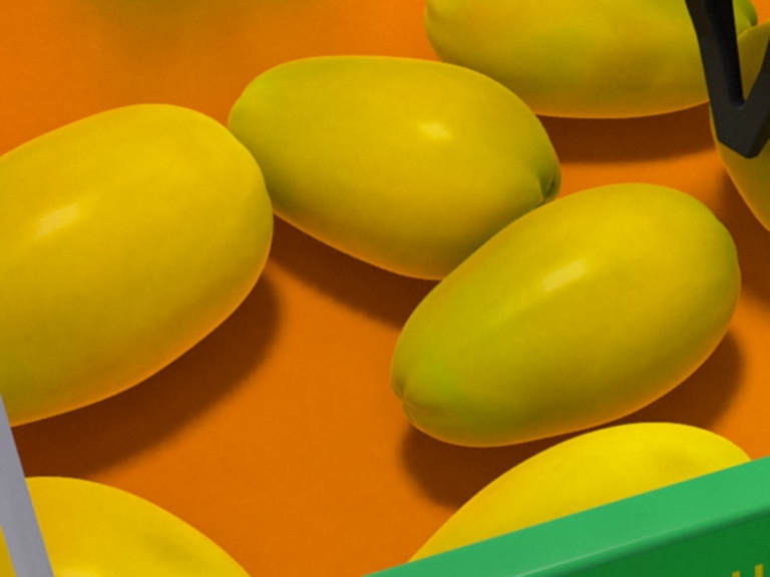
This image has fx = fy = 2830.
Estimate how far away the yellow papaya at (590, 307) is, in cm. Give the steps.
True size ~ 10.7 cm
Endpoints: (400, 402), (731, 237)
Size in pixels = sqrt((731 - 400)**2 + (402 - 237)**2) = 370 px
Depth = focal length * true size / size in pixels = 2830 * 10.7 / 370 = 81.8 cm
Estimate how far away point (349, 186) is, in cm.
84.1
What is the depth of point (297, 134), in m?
0.851
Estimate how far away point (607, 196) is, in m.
0.814
